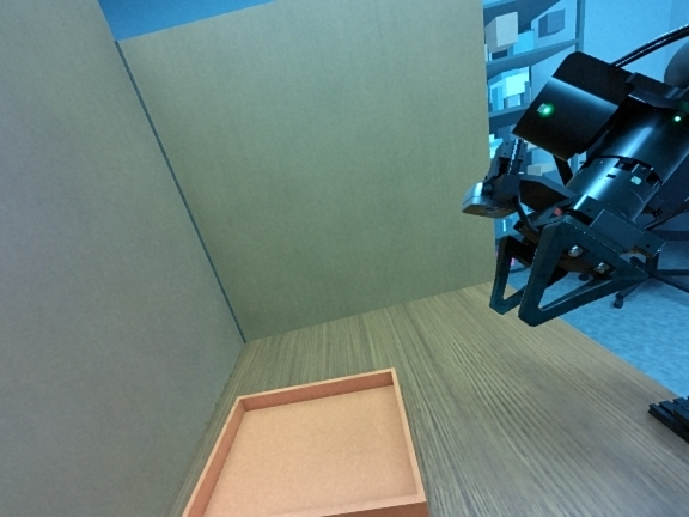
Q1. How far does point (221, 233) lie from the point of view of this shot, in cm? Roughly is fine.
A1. 71 centimetres from the camera.

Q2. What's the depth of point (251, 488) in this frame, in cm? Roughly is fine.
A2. Around 41 centimetres.

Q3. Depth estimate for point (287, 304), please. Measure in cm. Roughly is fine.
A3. About 79 centimetres.

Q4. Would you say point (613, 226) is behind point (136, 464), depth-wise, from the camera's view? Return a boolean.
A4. false

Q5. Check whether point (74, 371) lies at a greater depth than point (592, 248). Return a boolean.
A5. true

